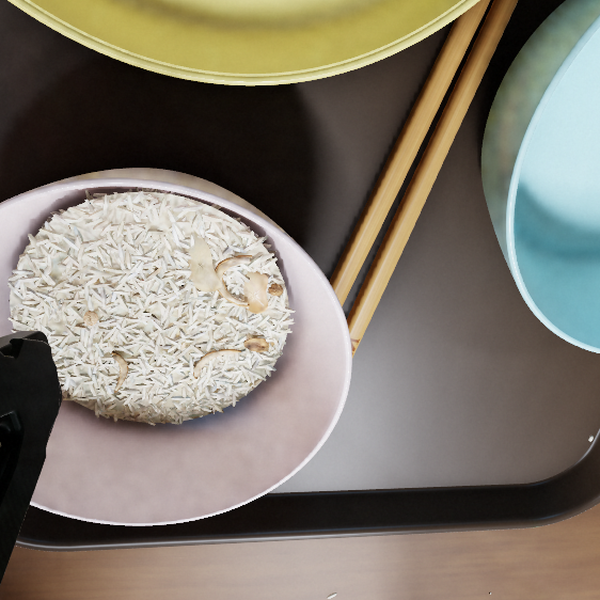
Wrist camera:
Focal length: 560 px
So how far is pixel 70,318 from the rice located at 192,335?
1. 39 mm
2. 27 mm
1
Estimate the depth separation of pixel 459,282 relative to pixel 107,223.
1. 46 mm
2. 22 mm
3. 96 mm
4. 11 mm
1
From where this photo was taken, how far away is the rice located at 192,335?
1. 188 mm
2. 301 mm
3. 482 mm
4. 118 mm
1
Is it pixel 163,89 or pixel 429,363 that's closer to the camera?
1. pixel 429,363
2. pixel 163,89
2
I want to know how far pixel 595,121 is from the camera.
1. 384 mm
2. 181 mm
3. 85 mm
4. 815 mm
2
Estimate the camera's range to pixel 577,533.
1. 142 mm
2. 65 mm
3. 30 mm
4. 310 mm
4
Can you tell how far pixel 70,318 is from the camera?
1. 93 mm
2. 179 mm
2
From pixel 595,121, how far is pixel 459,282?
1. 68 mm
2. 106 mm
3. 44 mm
1
